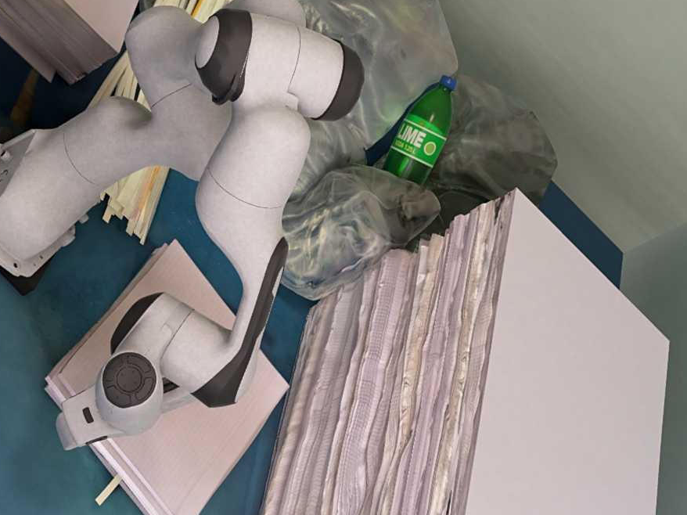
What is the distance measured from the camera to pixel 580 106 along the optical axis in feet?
14.63

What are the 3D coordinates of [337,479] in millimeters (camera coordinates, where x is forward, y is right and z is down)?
(3380, -9, 329)

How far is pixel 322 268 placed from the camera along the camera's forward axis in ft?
11.98

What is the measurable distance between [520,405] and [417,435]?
15.8 cm

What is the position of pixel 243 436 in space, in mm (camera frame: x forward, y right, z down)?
(3449, -151, 271)

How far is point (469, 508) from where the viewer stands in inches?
122.88

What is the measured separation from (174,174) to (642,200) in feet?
4.25

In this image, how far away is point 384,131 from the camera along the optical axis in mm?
3849

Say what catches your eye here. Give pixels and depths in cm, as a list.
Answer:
- green plastic bottle (429, 109): 386.6 cm

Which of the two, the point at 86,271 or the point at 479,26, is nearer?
the point at 86,271

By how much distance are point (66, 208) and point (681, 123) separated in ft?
5.31

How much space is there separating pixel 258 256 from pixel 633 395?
37.85 inches

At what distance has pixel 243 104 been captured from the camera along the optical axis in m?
2.80

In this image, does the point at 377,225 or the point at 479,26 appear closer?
the point at 377,225

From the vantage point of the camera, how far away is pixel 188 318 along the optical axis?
9.655 ft

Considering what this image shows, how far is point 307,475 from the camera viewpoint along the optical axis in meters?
3.45

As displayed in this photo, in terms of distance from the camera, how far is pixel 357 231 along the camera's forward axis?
143.12 inches

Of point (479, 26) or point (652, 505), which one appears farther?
point (479, 26)
